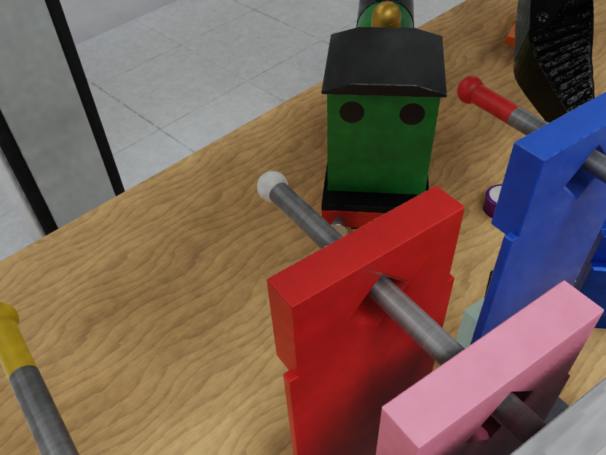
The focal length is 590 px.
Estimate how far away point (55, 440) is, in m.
0.092
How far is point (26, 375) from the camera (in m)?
0.100
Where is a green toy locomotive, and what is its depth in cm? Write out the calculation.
Location: (404, 70)
Edge pixels: (321, 93), (439, 98)
Size in the image = √((439 − 321)² + (98 − 93)²) = 118 px
True size ≈ 4.6 cm
Depth = focal length × true size / size in the image = 590 × 4.6 / 118 = 23.0 cm
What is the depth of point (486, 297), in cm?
15.3
